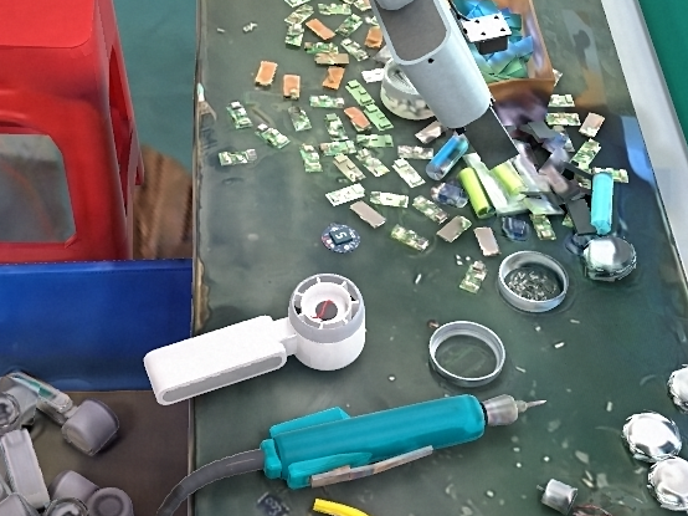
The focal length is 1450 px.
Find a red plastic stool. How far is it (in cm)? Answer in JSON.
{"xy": [44, 13], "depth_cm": 185.6}
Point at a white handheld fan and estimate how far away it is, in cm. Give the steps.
Position in the image: (246, 353)
Edge pixels: (150, 380), (365, 309)
Size in the image = √((365 - 150)² + (380 - 309)²) = 226 px
Real size ≈ 16.7 cm
Distance from the camera = focal length · real size / size in the image = 1450 · 16.7 / 226 = 107.1 cm
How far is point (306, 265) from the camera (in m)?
1.19
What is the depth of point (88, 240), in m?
2.00
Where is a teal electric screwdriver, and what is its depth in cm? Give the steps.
Position in the image: (292, 454)
Edge pixels: (264, 463), (515, 400)
Size in the image = √((515 - 264)² + (463 - 400)²) = 259 px
Real size ≈ 19.3 cm
Distance from the camera = focal length · real size / size in the image = 1450 · 19.3 / 259 = 108.1 cm
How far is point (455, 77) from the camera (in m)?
1.07
